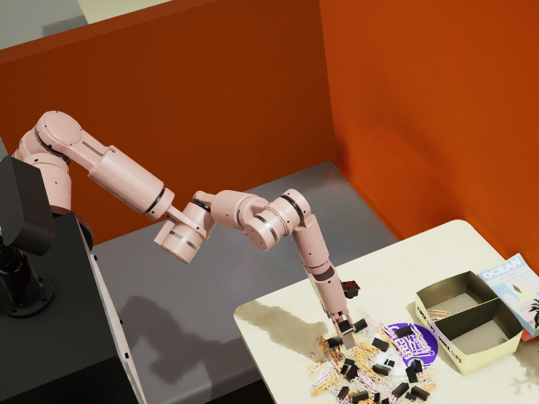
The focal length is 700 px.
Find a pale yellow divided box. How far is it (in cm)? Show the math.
Location: (481, 327)
Endpoints: (439, 281), (499, 359)
Span in the image = √((499 − 439)² + (359 − 281)²) = 98 px
True span ≈ 19.1 cm
Depth = focal length × true span ÷ span in the image = 700 × 19.1 ÷ 98 = 136.4 cm
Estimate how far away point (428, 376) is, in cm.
133.3
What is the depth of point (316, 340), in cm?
143.2
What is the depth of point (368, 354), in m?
1.39
